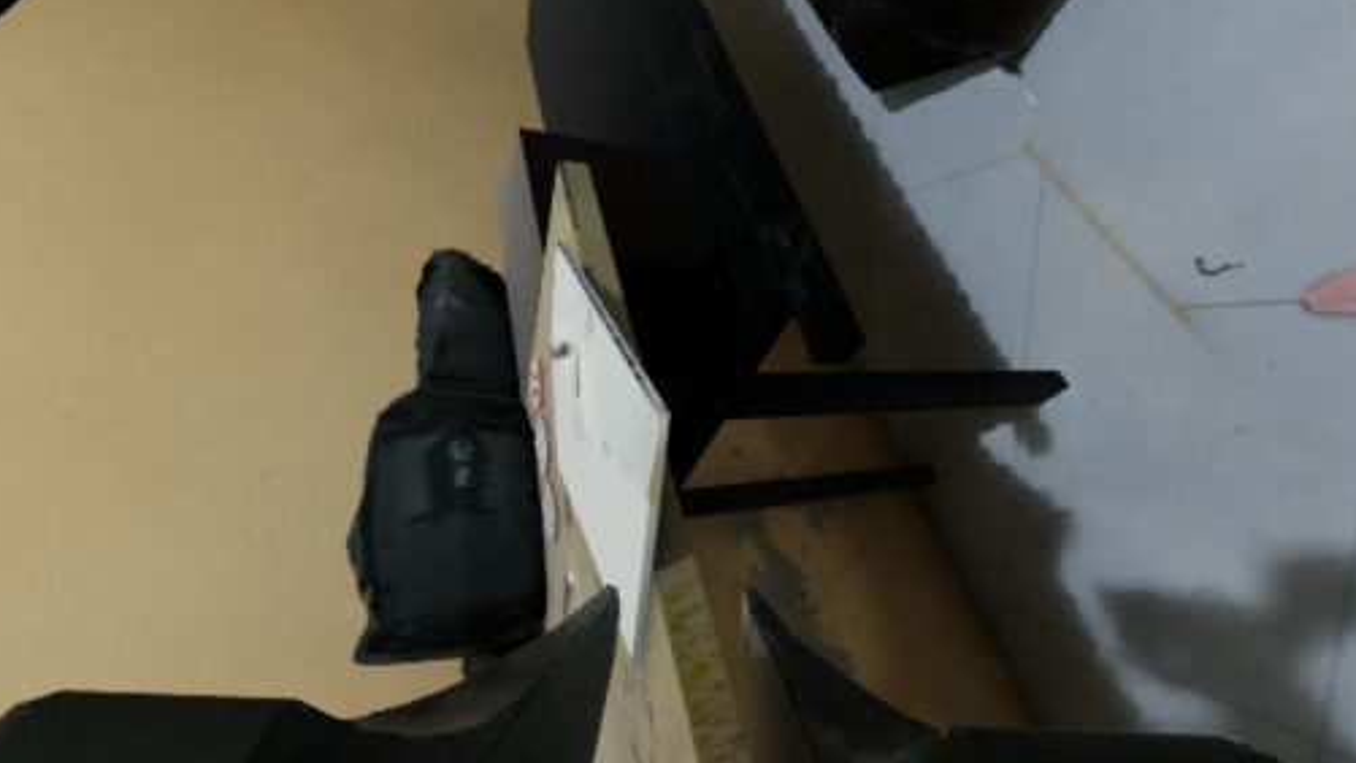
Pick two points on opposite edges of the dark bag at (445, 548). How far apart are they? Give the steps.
Real span: about 22.9 cm
Opposite edges: (445, 392), (445, 660)
Apparent span = 660 - 392 = 268 px
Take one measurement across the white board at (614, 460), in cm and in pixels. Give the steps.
Real span: about 14.4 cm
Opposite edges: (606, 309), (626, 646)
Apparent span = sqrt((626 - 606)^2 + (646 - 309)^2) = 338 px
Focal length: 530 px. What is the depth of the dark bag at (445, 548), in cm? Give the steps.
Depth = focal length * real span / apparent span = 530 * 22.9 / 268 = 45.3 cm
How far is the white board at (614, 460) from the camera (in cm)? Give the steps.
Depth = focal length * real span / apparent span = 530 * 14.4 / 338 = 22.6 cm
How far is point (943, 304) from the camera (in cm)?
83.5
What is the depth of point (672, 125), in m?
0.51
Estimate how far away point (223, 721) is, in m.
0.03
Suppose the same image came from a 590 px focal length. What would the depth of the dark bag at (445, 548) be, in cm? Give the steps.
Depth = focal length * real span / apparent span = 590 * 22.9 / 268 = 50.4 cm
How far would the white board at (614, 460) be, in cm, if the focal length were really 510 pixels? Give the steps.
Depth = focal length * real span / apparent span = 510 * 14.4 / 338 = 21.7 cm
